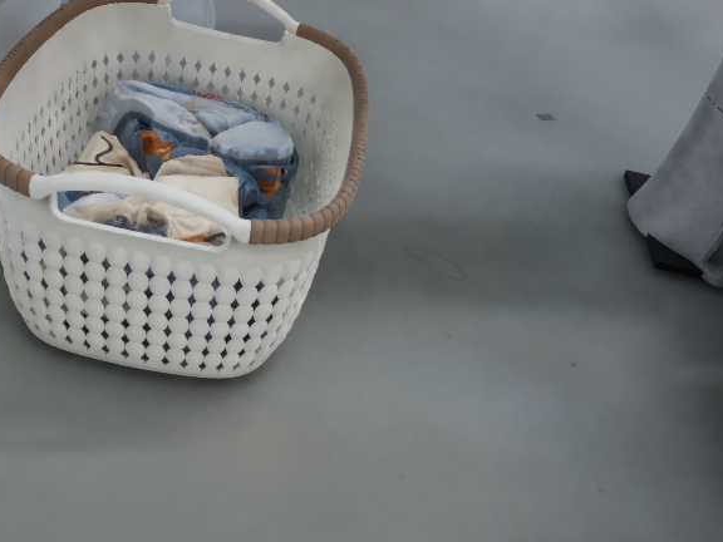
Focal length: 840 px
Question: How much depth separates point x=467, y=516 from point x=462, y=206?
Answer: Roughly 0.285 m

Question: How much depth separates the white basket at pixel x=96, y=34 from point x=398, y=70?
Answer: Roughly 0.376 m

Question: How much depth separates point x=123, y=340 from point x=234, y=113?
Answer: Roughly 0.162 m

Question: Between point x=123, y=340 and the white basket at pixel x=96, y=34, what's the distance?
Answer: Roughly 0.262 m

